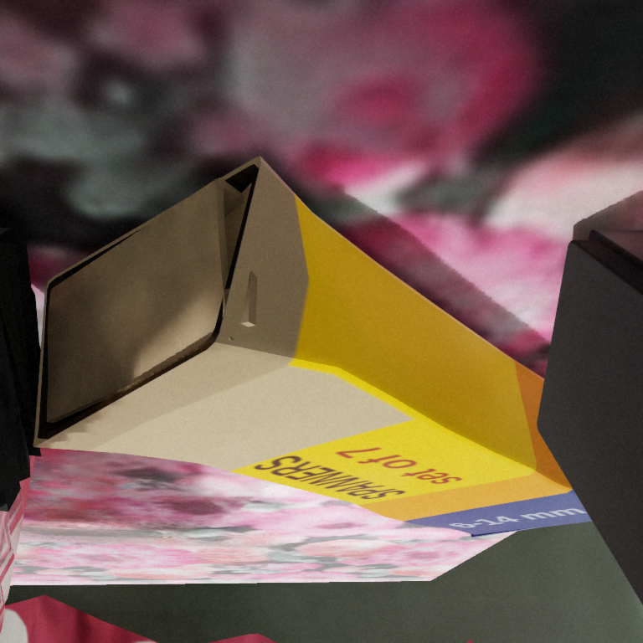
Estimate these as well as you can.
The left/right displacement of the point at x=450, y=497 relative to the tool tip is 2.6 cm right.
In the wrist camera image, the vertical offset of the point at x=389, y=510 from the gripper's pointing line is 4.6 cm down.
My fingers reach the point at x=468, y=522 once I move 3.4 cm right, 5.7 cm down and 3.1 cm forward.
Along the tool axis, the point at x=450, y=497 sits beyond the tool tip by 1.5 cm.
Moving straight along its axis, the tool tip reaches the level of the point at x=389, y=510 after 2.2 cm.
The up/down move of the end effector in its own frame that lines it up with the point at x=450, y=497 is 3.8 cm down.
Aligning the TCP with the point at x=389, y=510 requires a shift to the right.
